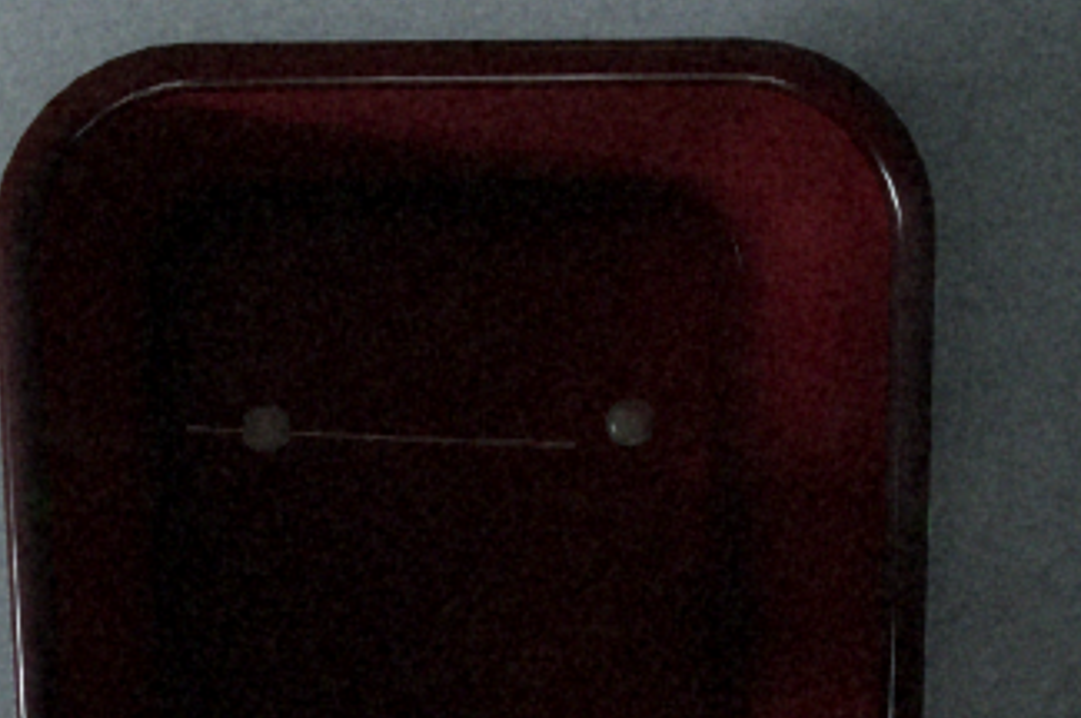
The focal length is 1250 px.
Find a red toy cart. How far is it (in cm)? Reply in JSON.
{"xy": [530, 583], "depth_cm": 8.6}
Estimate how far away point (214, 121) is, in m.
0.069
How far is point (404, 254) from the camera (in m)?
0.083
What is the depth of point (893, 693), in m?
0.068
